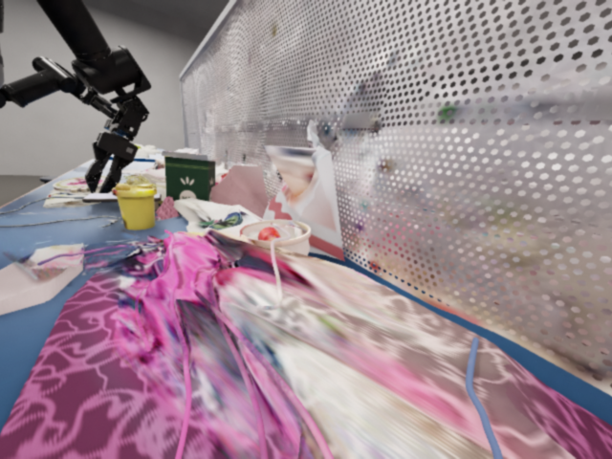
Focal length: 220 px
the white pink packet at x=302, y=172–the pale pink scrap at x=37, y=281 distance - 40 cm.
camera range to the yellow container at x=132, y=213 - 46 cm.
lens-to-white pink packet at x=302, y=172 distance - 44 cm.
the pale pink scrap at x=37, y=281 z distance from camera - 28 cm.
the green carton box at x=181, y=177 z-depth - 58 cm.
